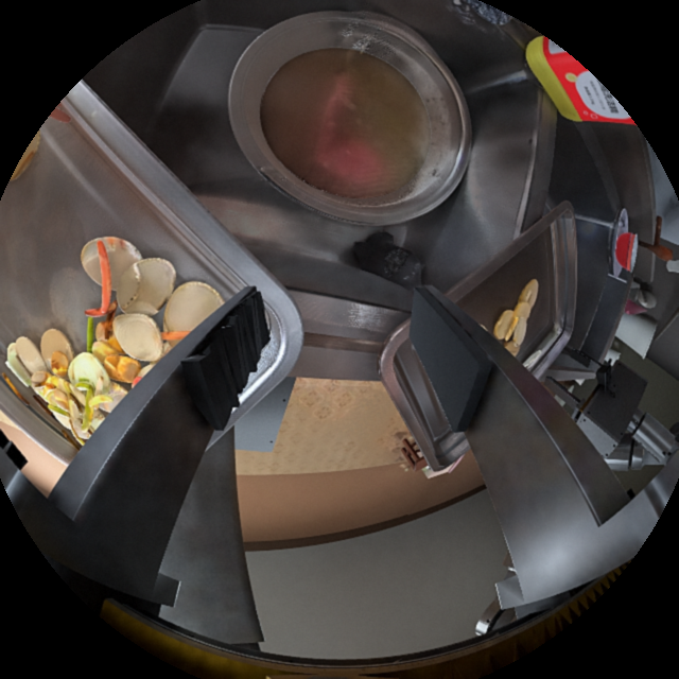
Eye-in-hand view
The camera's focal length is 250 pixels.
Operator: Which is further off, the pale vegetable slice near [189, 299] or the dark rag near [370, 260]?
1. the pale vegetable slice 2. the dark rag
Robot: 2
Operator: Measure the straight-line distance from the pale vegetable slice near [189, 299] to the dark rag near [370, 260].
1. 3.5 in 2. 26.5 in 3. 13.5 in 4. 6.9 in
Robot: 3
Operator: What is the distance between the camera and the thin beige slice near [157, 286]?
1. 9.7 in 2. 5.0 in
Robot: 2
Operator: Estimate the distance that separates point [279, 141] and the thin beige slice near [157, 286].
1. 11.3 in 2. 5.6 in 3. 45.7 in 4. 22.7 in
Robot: 1
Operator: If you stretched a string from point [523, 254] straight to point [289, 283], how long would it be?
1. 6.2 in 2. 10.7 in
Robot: 2
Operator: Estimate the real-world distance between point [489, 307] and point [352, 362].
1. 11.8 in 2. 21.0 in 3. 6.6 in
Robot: 3
